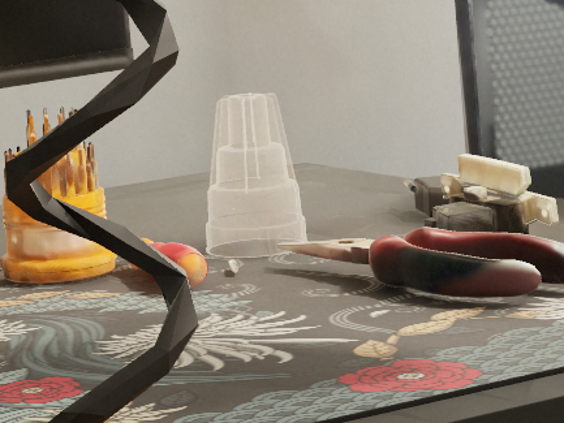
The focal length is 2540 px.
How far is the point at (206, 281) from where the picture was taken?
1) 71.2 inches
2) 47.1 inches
2) 47.1 inches
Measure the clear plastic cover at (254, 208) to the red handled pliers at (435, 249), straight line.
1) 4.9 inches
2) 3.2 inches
1) 4.9 inches
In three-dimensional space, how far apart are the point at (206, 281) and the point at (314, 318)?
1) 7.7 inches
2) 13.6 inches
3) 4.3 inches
3) 4.3 inches
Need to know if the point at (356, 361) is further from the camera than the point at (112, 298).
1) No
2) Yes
1) No
